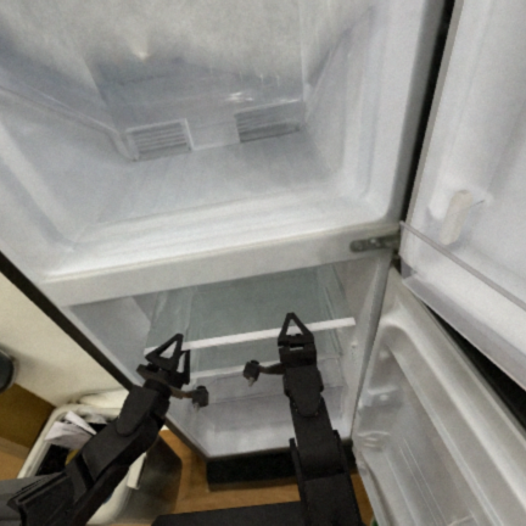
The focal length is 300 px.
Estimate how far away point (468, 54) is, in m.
0.173
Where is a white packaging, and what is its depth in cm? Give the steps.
Location: (73, 441)
Endpoints: (57, 445), (82, 420)
Apparent size = sqrt((82 - 57)^2 + (445 - 420)^2) = 35 px
True size: about 9.2 cm
Distance = focal length * true size / apparent size = 300 * 9.2 / 35 = 78.9 cm
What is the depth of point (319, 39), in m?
0.426
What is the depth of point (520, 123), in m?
0.195
